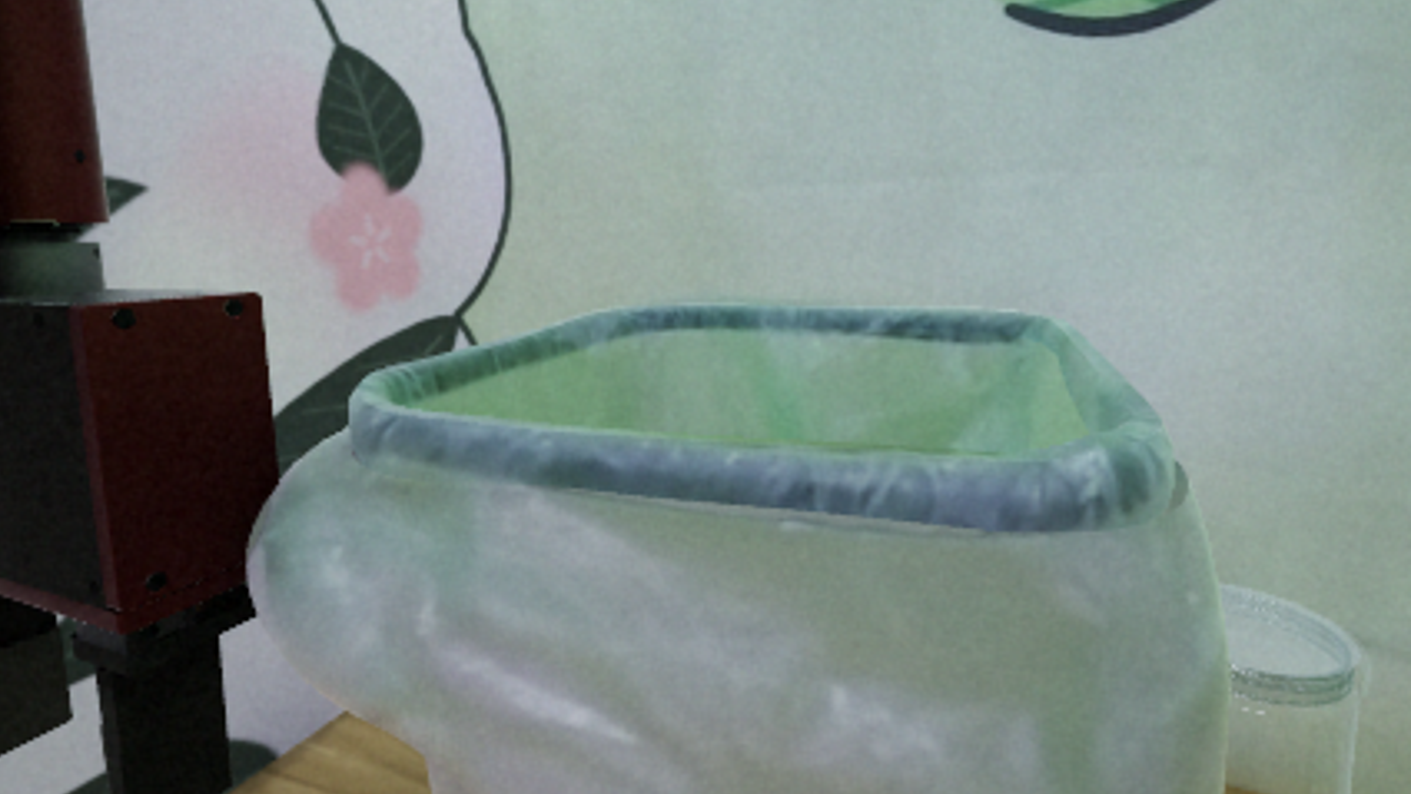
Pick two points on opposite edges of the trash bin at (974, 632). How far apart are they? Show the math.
Actual size ≈ 16.8 cm
Edges: (405, 740), (1227, 740)
Apparent size = 1227 - 405 = 822 px
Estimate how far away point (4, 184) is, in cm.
19.8
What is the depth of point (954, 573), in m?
0.14
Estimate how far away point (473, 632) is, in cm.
15.8
